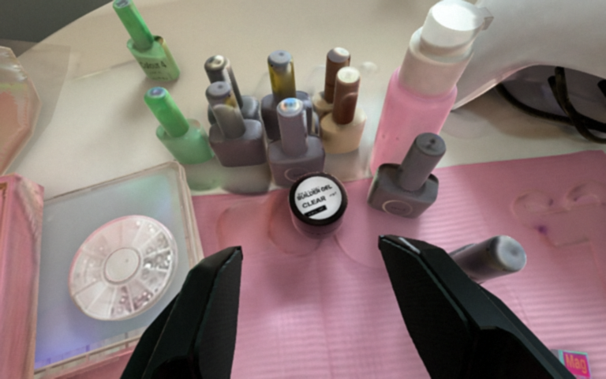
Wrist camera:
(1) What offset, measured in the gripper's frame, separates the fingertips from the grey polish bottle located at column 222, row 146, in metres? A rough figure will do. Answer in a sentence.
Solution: The TCP reaches the grey polish bottle located at column 222, row 146 after a tool-frame translation of 0.05 m left, 0.02 m up and 0.10 m forward.
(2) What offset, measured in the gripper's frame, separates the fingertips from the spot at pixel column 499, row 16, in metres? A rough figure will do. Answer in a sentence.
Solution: The TCP reaches the spot at pixel column 499, row 16 after a tool-frame translation of 0.14 m right, 0.10 m up and 0.12 m forward.
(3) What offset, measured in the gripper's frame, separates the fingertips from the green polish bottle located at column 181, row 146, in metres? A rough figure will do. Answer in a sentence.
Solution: The TCP reaches the green polish bottle located at column 181, row 146 after a tool-frame translation of 0.08 m left, 0.01 m up and 0.11 m forward.
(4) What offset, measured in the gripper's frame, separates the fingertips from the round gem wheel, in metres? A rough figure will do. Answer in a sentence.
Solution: The TCP reaches the round gem wheel after a tool-frame translation of 0.10 m left, 0.05 m down and 0.04 m forward.
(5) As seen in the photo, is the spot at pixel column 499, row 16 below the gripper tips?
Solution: No.
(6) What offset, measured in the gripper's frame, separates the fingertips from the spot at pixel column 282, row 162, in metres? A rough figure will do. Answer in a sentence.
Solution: The TCP reaches the spot at pixel column 282, row 162 after a tool-frame translation of 0.01 m left, 0.01 m up and 0.09 m forward.
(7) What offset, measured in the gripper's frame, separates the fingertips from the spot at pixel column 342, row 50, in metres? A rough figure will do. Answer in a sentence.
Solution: The TCP reaches the spot at pixel column 342, row 50 after a tool-frame translation of 0.03 m right, 0.07 m up and 0.10 m forward.
